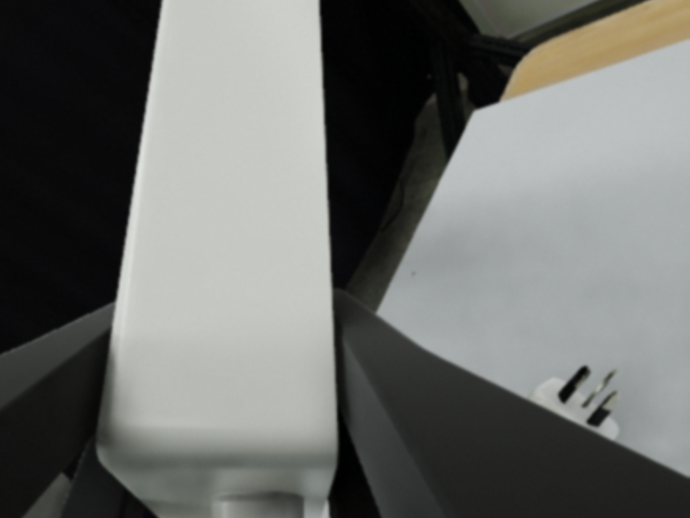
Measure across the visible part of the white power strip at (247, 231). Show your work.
Actual size ≈ 2.4 cm
Opposite edges: (126, 231), (328, 231)
Apparent size = 328 - 126 = 202 px
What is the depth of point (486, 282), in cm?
43.2
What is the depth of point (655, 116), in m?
0.407
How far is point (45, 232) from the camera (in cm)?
135.4
